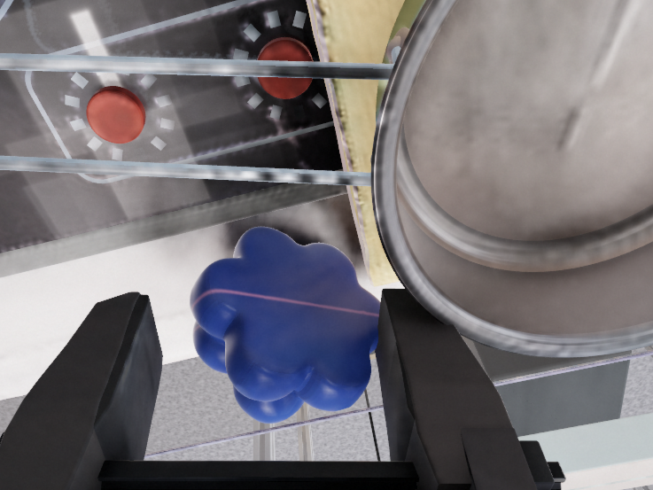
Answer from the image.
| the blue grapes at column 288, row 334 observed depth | 11.3 centimeters |
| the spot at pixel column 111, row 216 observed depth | 12.9 centimeters |
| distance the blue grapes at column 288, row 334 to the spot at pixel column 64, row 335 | 8.0 centimeters |
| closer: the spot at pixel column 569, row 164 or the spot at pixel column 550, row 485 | The spot at pixel column 550, row 485 |
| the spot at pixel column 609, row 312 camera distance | 12.4 centimeters |
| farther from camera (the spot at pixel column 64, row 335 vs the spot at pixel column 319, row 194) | The spot at pixel column 64, row 335 |
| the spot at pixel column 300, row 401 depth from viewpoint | 12.2 centimeters |
